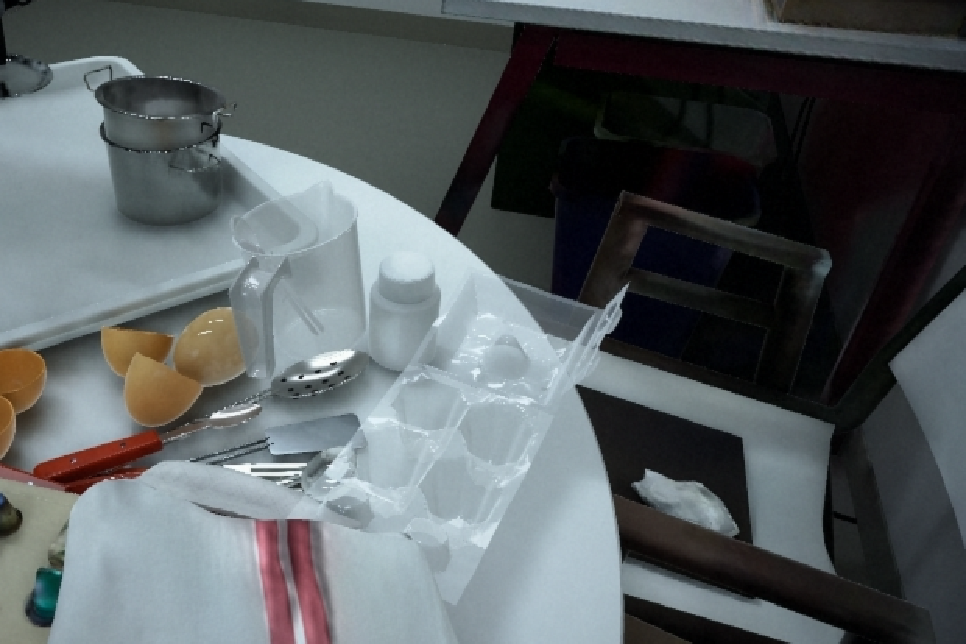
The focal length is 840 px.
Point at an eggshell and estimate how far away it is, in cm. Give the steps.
Pixel: (170, 396)
Edges: (124, 380), (186, 411)
Size in the image = sqrt((186 - 124)**2 + (411 - 380)**2) = 69 px
Real size ~ 4.0 cm
Depth = focal length * real size / size in the image = 840 * 4.0 / 69 = 48.7 cm
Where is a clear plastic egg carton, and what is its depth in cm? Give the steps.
Pixel: (479, 368)
Edges: (404, 369), (538, 448)
Size in the image = sqrt((538 - 404)**2 + (448 - 369)**2) = 156 px
Real size ~ 9.2 cm
Depth = focal length * real size / size in the image = 840 * 9.2 / 156 = 49.5 cm
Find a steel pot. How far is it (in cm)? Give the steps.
Pixel: (150, 192)
Edges: (110, 173), (221, 170)
Size in the image = sqrt((221 - 110)**2 + (173 - 170)**2) = 111 px
Real size ~ 8.7 cm
Depth = focal length * real size / size in the image = 840 * 8.7 / 111 = 65.8 cm
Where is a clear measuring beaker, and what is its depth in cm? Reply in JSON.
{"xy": [307, 265], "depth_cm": 49.4}
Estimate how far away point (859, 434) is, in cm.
145.0
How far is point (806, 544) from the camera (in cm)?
90.3
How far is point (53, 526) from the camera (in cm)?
38.1
